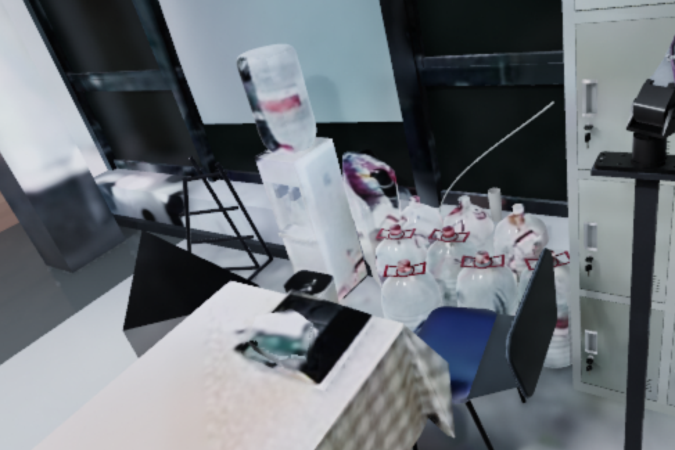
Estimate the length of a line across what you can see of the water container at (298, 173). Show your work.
Physical size: about 37.6 cm
Endpoints: (263, 183), (337, 164)
Size in the image = sqrt((337 - 263)^2 + (183 - 164)^2) = 76 px
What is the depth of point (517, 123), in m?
2.384
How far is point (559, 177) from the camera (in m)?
2.421
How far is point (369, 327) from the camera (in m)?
1.423
